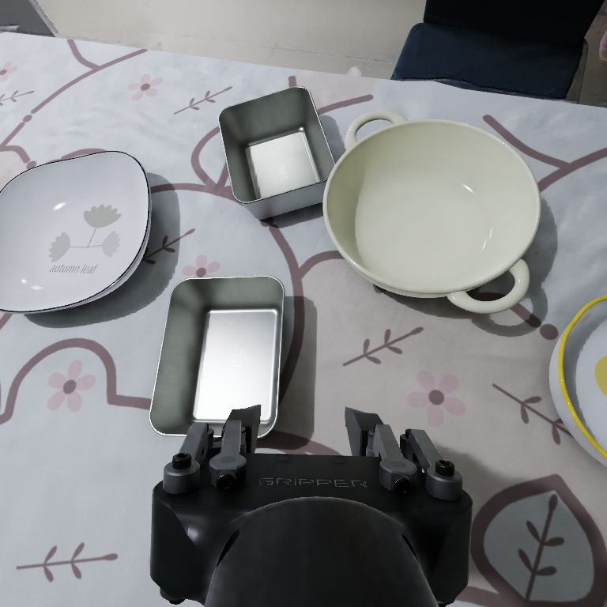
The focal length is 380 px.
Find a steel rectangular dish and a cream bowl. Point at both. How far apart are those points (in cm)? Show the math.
Steel rectangular dish: at (277, 133), depth ≈ 43.5 cm
Cream bowl: at (412, 186), depth ≈ 37.8 cm
Offset across the image ≈ 16.1 cm
Depth offset = 43.5 - 37.8 = 5.7 cm
Straight-line distance = √(offset across the image² + depth offset²) = √(16.1² + 5.7²) = 17.1 cm
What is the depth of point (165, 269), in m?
0.391
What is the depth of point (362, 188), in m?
0.376
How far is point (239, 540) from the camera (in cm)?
8.0
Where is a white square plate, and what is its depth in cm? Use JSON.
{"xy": [65, 219], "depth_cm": 43.0}
